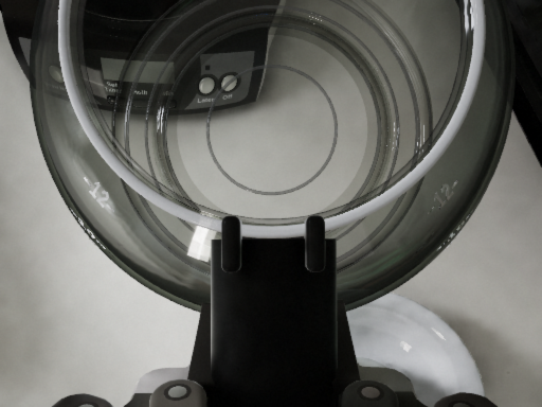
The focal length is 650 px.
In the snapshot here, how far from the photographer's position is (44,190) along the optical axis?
1.298ft

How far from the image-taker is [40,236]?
0.395 metres

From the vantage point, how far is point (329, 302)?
0.475 feet

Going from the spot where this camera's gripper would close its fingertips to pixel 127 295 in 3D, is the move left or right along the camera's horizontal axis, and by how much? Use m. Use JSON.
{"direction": "left", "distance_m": 0.088}

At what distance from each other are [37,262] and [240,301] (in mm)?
286

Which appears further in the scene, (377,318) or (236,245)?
(377,318)

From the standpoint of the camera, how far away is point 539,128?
0.415 m

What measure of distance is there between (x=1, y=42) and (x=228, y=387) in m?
0.331

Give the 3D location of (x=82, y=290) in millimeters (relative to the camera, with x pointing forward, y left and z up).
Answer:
(393, 115, -53)

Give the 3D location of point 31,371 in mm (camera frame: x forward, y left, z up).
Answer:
(392, 145, -102)

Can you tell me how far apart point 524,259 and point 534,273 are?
0.035 ft

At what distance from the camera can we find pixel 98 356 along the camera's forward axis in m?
0.392

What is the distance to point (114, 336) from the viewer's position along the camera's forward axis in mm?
392

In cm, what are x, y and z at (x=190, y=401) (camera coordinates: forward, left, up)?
(13.5, 1.7, -4.1)

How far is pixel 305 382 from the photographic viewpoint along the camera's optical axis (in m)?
0.142

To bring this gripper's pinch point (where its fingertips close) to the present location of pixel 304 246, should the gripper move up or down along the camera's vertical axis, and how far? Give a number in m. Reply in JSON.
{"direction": "up", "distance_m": 0.028}

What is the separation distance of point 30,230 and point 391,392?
0.310 m

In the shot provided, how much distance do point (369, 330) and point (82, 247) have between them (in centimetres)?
18.1

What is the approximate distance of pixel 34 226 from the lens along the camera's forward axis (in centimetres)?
39.5

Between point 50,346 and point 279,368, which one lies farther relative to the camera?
point 50,346

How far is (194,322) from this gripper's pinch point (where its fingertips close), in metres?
0.216

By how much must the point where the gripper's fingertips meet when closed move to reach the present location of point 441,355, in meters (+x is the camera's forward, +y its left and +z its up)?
(0.181, -0.096, -0.048)

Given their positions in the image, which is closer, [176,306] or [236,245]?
[236,245]

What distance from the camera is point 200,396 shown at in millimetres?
137

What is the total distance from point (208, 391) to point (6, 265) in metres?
0.288
